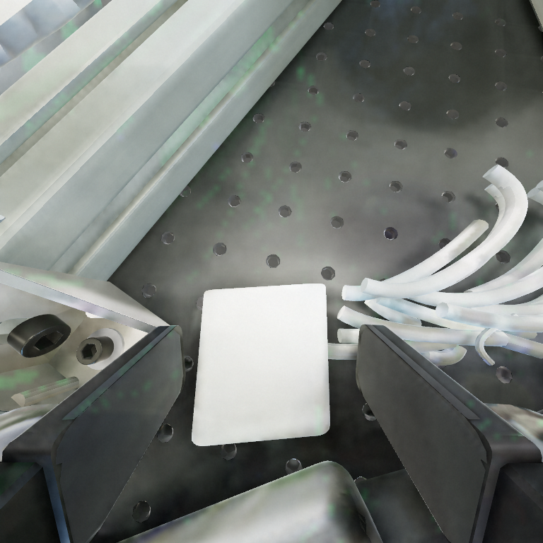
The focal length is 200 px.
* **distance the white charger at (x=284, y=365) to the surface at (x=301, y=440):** 4 centimetres.
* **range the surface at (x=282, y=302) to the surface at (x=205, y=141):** 8 centimetres.
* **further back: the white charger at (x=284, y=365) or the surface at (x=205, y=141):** The surface at (x=205, y=141).
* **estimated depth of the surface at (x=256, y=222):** 9 centimetres.
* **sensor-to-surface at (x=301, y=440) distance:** 8 centimetres.
